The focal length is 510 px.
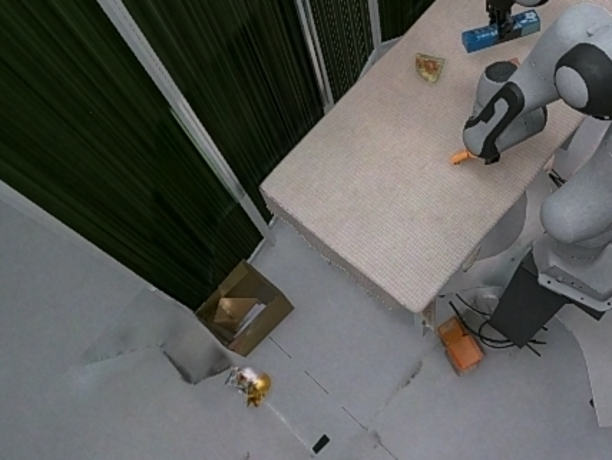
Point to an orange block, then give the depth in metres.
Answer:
[456,344], 1.909 metres

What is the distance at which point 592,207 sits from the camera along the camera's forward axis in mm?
927

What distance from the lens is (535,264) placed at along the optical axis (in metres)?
1.30

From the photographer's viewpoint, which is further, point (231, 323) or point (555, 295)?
point (231, 323)

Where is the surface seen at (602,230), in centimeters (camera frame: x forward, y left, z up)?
(96.2, -54.1, 0.0)

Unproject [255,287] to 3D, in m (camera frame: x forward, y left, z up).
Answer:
(2.187, 0.219, -0.243)

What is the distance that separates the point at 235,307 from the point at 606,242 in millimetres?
1273

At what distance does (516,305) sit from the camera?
160.0 cm

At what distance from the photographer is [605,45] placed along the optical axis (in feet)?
2.36

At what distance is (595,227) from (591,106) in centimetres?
29.2

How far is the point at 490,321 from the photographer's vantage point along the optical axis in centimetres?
192.2

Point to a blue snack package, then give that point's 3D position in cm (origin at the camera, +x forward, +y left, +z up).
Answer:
(480,35), at (143.5, -48.8, 54.8)

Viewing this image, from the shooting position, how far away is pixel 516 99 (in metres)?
0.95

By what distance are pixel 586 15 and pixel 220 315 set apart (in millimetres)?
1535

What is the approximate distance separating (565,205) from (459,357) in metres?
1.06

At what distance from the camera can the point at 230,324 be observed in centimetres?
193.2

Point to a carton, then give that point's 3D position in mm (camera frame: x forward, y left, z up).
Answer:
(255, 308), at (1894, 190, -288)

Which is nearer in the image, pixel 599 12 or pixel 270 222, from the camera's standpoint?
pixel 599 12

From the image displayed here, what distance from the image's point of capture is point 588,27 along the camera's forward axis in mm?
791

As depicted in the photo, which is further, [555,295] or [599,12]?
[555,295]
